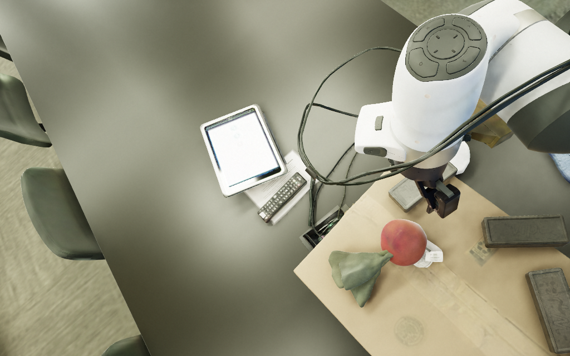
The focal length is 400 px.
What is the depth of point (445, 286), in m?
0.72
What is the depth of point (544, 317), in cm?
63.4
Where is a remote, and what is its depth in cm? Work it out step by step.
Location: (279, 201)
Opposite edges: (261, 218), (302, 176)
Apparent size = sqrt((302 - 261)^2 + (218 - 176)^2) = 59 px
True size ≈ 16.6 cm
Depth = focal length * true size / apparent size = 400 * 16.6 / 59 = 112.5 cm
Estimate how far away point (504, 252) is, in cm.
71.0
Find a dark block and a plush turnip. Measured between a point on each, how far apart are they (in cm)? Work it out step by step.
Dark block: pixel (504, 235), depth ≈ 69.2 cm
Plush turnip: pixel (358, 276), depth ≈ 72.1 cm
Offset across the image ≈ 26.0 cm
Depth offset = 72.1 - 69.2 = 2.9 cm
Straight-line distance = sqrt(offset across the image^2 + depth offset^2) = sqrt(26.0^2 + 2.9^2) = 26.2 cm
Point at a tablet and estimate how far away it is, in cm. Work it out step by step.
Location: (229, 137)
Opposite edges: (212, 162), (274, 137)
Apparent size = sqrt((274 - 212)^2 + (162 - 137)^2) = 67 px
True size ≈ 20.4 cm
Depth = focal length * true size / apparent size = 400 * 20.4 / 67 = 121.8 cm
